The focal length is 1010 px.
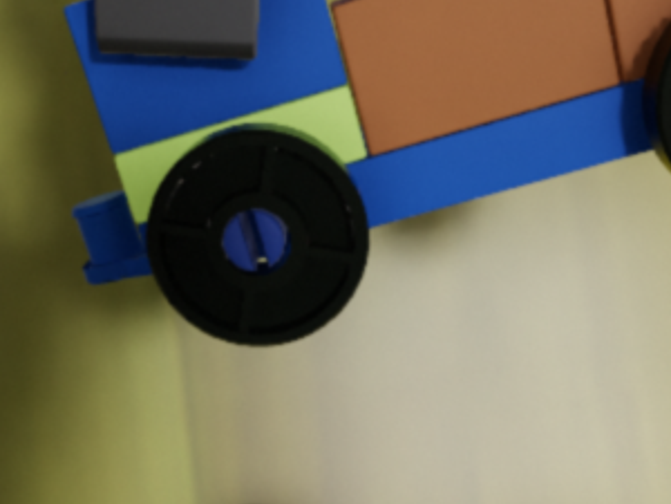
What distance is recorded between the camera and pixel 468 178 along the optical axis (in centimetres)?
12.6

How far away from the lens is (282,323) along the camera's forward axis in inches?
4.97

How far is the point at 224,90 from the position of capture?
0.123 metres

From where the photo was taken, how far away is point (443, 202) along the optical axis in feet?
0.417

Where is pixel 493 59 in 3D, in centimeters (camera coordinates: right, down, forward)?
(1.8, -2.2, 12.3)

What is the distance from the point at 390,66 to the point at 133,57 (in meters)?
0.031

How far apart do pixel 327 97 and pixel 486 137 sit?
0.020 meters

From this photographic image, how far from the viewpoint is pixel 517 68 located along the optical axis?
12.3 cm

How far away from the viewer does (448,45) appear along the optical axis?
12.2cm

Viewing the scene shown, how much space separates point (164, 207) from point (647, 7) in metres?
0.060

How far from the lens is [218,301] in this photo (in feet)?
0.411

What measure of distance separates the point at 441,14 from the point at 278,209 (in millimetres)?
29

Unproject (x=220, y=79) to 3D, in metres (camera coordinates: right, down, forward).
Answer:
(-0.014, -0.021, 0.123)

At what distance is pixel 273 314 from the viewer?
0.126 metres

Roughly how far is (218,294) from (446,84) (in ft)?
0.122

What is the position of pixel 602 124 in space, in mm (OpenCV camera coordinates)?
(31, -15, 125)

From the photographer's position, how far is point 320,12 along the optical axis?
121 mm

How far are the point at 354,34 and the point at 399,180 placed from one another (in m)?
0.018
